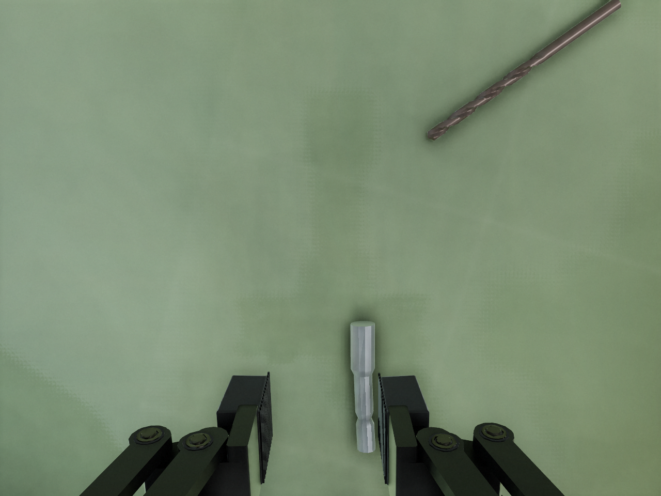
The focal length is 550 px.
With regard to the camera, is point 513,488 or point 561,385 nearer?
point 513,488

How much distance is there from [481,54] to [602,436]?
0.12m

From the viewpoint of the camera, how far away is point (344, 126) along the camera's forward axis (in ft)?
0.50

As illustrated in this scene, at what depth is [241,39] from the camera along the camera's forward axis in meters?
0.15

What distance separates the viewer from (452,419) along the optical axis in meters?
0.16

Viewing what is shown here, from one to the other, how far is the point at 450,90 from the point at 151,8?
0.280ft

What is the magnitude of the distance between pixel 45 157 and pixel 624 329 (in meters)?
0.17

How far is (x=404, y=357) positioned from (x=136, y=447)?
8.2cm

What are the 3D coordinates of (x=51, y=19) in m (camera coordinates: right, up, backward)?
(-0.077, 0.063, -0.151)

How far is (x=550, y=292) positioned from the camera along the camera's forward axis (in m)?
0.16

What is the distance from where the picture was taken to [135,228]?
156 millimetres

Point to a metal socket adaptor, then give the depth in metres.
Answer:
(362, 354), 0.151 metres

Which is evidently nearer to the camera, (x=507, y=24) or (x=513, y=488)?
(x=513, y=488)

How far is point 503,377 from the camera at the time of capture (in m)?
0.16

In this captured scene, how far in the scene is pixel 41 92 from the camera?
0.500 ft

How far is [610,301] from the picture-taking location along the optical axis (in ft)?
0.51

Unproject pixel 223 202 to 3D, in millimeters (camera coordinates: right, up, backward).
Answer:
(-30, 13, -155)
